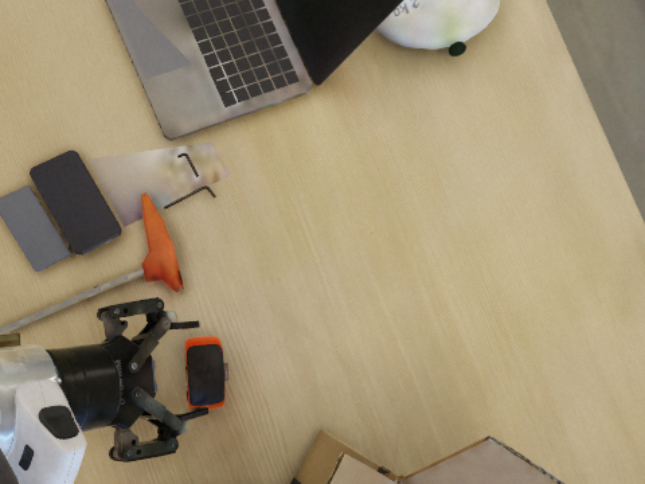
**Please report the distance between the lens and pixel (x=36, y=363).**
45.8 centimetres

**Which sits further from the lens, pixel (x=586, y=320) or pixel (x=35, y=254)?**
Pixel (x=586, y=320)

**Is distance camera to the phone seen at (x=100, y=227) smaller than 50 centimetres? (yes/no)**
No

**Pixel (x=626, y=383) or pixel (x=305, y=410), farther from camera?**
Pixel (x=626, y=383)

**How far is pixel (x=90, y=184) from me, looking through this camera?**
69.5 centimetres

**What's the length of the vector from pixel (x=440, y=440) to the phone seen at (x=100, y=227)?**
49.4 centimetres

